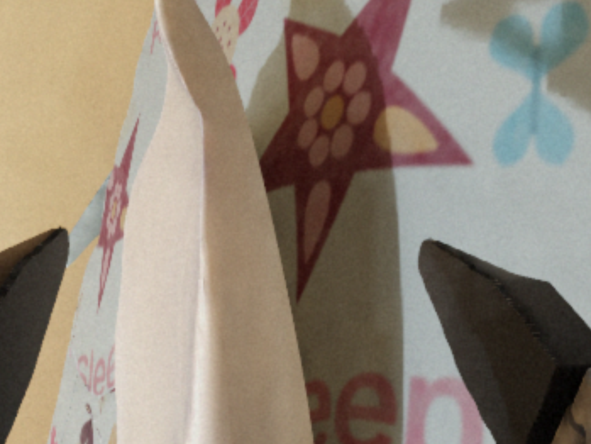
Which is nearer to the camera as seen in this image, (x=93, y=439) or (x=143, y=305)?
(x=143, y=305)

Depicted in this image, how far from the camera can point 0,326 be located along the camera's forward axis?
7.8 cm

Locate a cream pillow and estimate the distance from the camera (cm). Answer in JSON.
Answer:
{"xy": [204, 217], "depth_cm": 22.3}

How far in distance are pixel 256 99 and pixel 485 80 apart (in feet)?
0.81

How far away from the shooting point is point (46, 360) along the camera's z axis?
4.116ft

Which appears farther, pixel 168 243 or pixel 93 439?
pixel 93 439

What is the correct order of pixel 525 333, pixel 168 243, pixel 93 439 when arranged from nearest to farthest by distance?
1. pixel 525 333
2. pixel 168 243
3. pixel 93 439

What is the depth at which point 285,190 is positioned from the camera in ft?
1.44

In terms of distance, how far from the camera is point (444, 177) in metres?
0.31

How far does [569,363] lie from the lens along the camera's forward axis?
0.08 metres

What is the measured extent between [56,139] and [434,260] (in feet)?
3.58

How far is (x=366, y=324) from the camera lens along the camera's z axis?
33.7 centimetres

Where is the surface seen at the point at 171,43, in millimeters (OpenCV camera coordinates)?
(-56, -84, 273)

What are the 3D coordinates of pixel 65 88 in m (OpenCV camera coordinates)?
(-0.424, -0.255, 1.063)

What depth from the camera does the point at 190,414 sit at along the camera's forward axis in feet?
0.67

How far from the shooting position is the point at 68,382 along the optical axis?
884mm

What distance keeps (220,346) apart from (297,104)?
26.6cm

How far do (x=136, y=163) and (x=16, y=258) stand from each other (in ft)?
2.25
